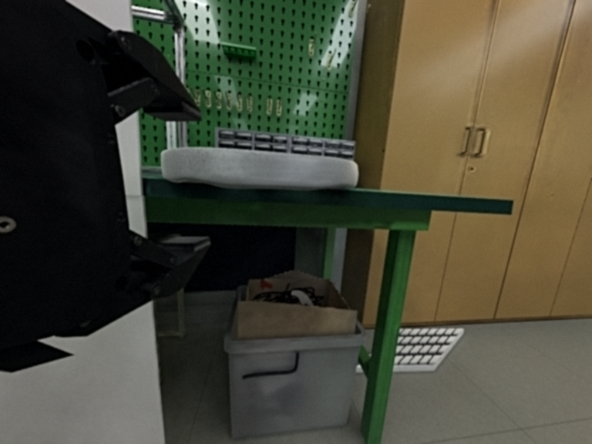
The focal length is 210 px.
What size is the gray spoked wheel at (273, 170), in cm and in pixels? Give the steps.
Actual size ≈ 23.4 cm
Opposite edges: (161, 163), (357, 176)
Apparent size = √((357 − 161)² + (176 − 163)²) = 196 px
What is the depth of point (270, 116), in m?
1.09
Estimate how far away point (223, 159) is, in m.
0.20
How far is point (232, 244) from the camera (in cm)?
127.2
